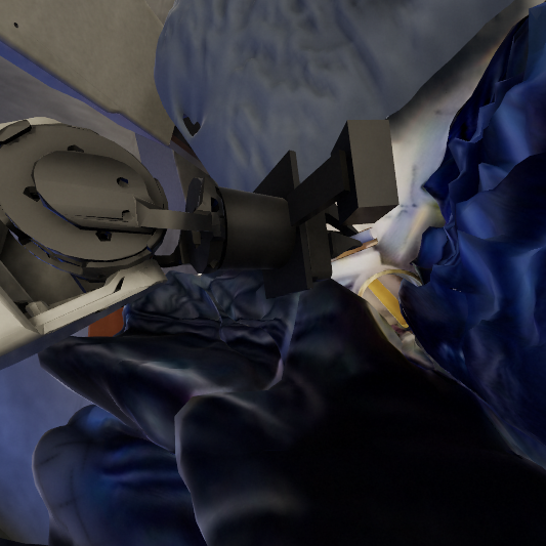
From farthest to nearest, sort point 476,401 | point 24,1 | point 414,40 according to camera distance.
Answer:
point 24,1 → point 414,40 → point 476,401

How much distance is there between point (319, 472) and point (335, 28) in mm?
399

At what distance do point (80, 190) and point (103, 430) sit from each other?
0.947ft

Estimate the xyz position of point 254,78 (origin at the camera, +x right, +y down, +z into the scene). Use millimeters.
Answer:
(-15, -189, 301)

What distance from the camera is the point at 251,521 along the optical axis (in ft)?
0.385

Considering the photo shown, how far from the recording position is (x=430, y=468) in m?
0.139

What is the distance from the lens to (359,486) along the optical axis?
0.129m

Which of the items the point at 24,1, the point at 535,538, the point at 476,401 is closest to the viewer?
the point at 535,538

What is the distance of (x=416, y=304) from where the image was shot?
8.86 inches

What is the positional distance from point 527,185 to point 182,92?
0.381m

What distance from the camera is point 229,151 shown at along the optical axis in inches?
12.72

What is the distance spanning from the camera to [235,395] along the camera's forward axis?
0.170 meters

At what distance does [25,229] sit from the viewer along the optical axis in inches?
4.38

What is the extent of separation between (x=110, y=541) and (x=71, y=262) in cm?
25.9

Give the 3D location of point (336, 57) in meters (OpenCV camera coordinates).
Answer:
(0.068, -0.200, 0.285)

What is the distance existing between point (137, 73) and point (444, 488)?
699mm

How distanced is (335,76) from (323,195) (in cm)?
20.8

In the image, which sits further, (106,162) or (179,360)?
(179,360)

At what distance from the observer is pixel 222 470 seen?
14.0cm

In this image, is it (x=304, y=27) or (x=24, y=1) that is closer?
(x=304, y=27)

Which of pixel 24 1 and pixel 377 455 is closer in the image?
pixel 377 455

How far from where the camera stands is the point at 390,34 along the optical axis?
0.274 metres

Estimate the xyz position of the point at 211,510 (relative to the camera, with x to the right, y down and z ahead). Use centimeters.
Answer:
(-4.1, 16.2, 12.9)
